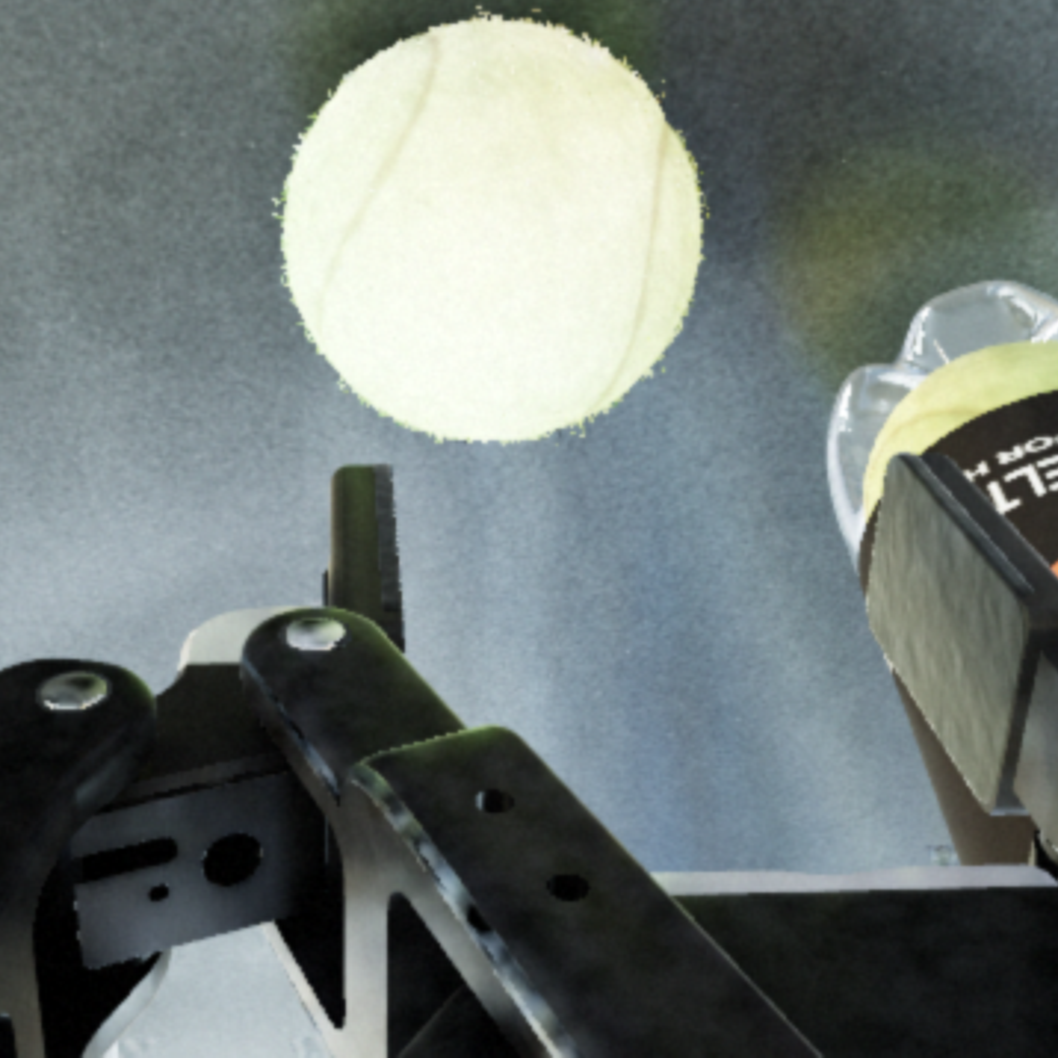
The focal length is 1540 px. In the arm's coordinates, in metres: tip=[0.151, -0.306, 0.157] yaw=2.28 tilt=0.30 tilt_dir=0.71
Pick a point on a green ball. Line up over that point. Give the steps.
Green ball: pixel (495, 276)
Spot straight below the gripper: (563, 209)
Error right in the picture: about -0.009 m
Error up in the picture: about -0.008 m
Picture right, in the arm's axes = (cos(yaw), sin(yaw)) = (cos(2.28), sin(2.28)) = (-0.651, 0.759)
Picture up, in the arm's axes = (-sin(yaw), cos(yaw)) = (-0.759, -0.651)
Move = error right * picture right + error up * picture up = -0.009 * (-0.651, 0.759) + (-0.008) * (-0.759, -0.651) = (0.012, -0.002) m
Target = tip + move = (0.151, -0.306) + (0.012, -0.002) = (0.163, -0.308) m
Distance to move = sqrt(0.012^2 + (-0.002)^2) = 0.012 m
Already lined up (within 0.02 m)? 0.012 < 0.02, so yes
